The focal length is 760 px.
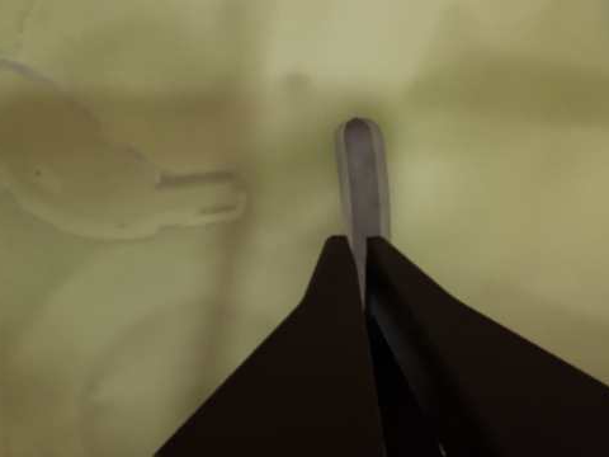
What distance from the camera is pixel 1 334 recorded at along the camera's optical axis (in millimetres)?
167

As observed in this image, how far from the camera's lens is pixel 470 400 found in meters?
0.072

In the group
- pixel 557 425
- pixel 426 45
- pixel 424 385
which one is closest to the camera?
pixel 557 425

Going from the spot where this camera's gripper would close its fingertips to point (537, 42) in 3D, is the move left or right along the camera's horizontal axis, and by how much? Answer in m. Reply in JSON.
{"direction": "right", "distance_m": 0.038}

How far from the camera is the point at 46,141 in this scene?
156 millimetres

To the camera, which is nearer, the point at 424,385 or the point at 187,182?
the point at 424,385

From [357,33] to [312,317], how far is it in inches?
3.09

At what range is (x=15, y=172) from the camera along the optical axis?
157 mm

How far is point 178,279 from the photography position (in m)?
0.165

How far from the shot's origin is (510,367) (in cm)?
8.0

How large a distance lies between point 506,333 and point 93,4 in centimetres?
10.5

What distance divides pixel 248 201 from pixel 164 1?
1.71 inches

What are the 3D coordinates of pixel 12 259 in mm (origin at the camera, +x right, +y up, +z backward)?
(-63, -7, -162)

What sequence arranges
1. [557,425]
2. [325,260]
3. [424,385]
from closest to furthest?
[557,425], [424,385], [325,260]

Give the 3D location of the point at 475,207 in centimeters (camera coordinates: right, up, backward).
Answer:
(3.6, 0.4, -16.4)

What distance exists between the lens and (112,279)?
0.540 ft

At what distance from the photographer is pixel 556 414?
70 millimetres

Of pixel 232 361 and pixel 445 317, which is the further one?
pixel 232 361

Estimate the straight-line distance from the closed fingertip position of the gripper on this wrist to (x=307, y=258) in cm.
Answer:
3.0

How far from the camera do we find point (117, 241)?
0.162m

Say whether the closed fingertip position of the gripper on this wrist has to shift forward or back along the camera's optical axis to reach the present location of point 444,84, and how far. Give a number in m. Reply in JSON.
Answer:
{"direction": "forward", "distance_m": 0.019}

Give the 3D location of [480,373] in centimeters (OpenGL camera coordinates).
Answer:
(1.8, -1.5, -7.8)

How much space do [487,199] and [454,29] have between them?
0.036 meters

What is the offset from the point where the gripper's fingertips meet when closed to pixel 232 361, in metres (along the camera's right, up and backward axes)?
(-0.025, -0.023, -0.034)

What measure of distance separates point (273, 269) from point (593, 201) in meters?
0.070

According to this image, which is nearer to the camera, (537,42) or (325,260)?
(325,260)
